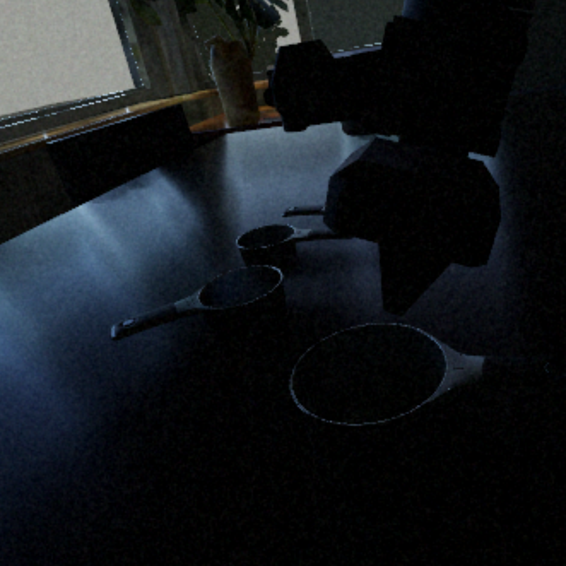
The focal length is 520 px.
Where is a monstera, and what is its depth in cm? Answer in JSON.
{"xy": [229, 53], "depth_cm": 153.6}
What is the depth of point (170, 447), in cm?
31.8
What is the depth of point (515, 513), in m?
0.236
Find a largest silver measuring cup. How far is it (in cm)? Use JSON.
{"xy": [351, 377], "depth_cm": 32.7}
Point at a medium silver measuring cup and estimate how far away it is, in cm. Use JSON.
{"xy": [247, 306], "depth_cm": 40.4}
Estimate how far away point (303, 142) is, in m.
1.170
